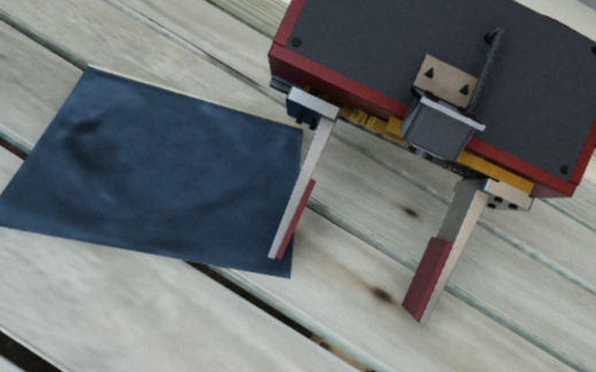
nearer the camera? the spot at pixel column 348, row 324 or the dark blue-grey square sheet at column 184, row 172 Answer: the spot at pixel column 348, row 324
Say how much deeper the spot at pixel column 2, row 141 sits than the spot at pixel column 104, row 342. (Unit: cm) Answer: about 48.2 cm
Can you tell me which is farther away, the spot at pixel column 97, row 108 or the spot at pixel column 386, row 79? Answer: the spot at pixel column 97, row 108
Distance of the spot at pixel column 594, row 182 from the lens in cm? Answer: about 35.5 cm
